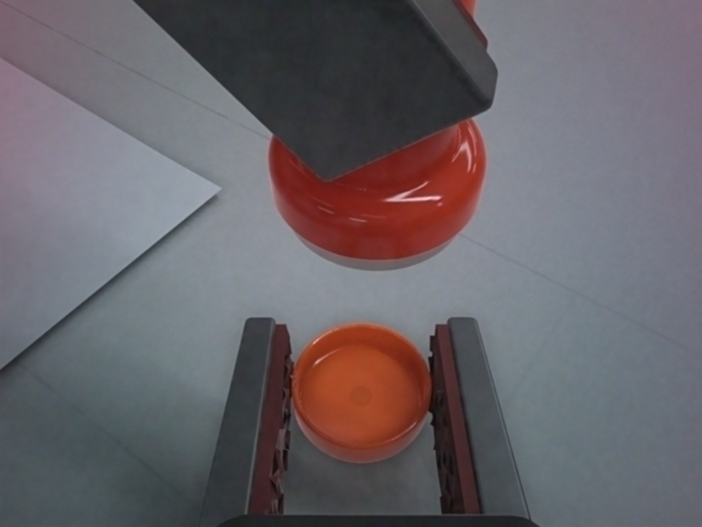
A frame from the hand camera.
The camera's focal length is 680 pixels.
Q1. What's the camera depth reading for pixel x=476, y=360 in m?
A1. 0.114 metres

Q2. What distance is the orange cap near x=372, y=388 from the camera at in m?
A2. 0.128 metres

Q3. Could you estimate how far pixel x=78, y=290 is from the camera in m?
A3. 0.161 metres

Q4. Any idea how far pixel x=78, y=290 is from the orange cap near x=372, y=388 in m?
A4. 0.078 metres

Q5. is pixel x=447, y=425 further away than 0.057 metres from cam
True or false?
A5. True

